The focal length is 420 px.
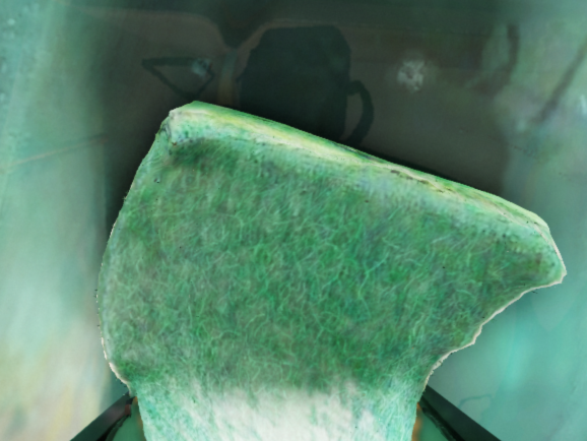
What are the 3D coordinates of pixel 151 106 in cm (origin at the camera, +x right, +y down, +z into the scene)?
(-2.8, -2.3, 8.0)

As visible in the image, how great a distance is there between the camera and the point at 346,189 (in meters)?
0.065

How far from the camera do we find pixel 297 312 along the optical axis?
68 millimetres

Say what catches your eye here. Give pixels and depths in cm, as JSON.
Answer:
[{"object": "green wavy sponge", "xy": [325, 294], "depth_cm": 6.8}]

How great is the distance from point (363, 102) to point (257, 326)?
46 mm

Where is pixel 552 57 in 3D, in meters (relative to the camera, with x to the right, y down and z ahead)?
(0.049, -0.031, 0.080)

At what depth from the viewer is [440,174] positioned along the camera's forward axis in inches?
3.39

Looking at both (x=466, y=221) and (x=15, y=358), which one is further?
(x=15, y=358)

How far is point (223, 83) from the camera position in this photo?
7.9 cm

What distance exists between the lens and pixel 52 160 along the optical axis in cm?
8.2

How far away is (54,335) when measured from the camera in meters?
0.094

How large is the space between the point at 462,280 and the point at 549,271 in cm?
1.3

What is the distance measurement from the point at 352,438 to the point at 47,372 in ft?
0.232

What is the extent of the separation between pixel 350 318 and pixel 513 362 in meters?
0.054

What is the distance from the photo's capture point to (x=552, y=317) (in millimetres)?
99

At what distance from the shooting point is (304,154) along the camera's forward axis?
63 mm
